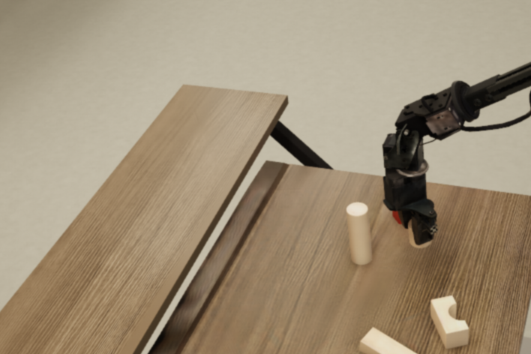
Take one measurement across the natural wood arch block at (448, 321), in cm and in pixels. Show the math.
True span ≈ 6.7 cm
Opposite edges: (438, 298), (460, 346)
Span in pixels = √((460 − 438)² + (346 − 298)²) = 53 px
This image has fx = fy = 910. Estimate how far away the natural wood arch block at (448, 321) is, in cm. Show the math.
Depth = focal length × true span ÷ span in pixels = 910 × 6.7 ÷ 53 = 115.0 cm
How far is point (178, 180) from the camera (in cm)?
124.6
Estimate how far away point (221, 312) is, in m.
1.22
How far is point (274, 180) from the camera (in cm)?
144.2
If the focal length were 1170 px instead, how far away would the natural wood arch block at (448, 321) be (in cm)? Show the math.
Depth = focal length × true span ÷ span in pixels = 1170 × 6.7 ÷ 53 = 147.9 cm
